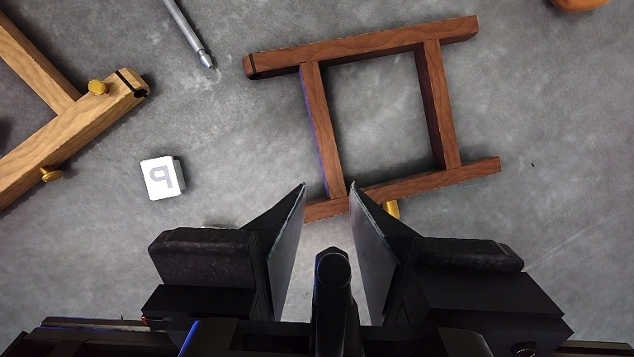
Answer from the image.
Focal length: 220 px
[request] What translation, sideways and vertical only, points the jaws at the rod at (186, 26)?
[A] right by 106 mm, down by 91 mm
[B] left by 106 mm, down by 91 mm
[C] right by 106 mm, up by 91 mm
[D] left by 106 mm, up by 91 mm
[reply] [D] left by 106 mm, up by 91 mm
[request] Which would be closer to the fingertips, pixel (65, 42) or pixel (327, 81)?
[A] pixel (65, 42)
[B] pixel (327, 81)
[reply] [B] pixel (327, 81)
[request] how far should the hand go to the side and up or down to be in front of pixel (589, 11)
[A] left by 252 mm, up by 109 mm
[B] left by 252 mm, down by 109 mm
[C] right by 252 mm, up by 109 mm
[D] right by 252 mm, down by 109 mm
[reply] [C] right by 252 mm, up by 109 mm
[request] depth of the rod at (186, 26)
[A] 164 mm
[B] 303 mm
[reply] [A] 164 mm
[request] What is the depth gap between the gripper fingertips and pixel (589, 11), along the approach direction only?
[A] 159 mm
[B] 90 mm
[reply] [A] 159 mm
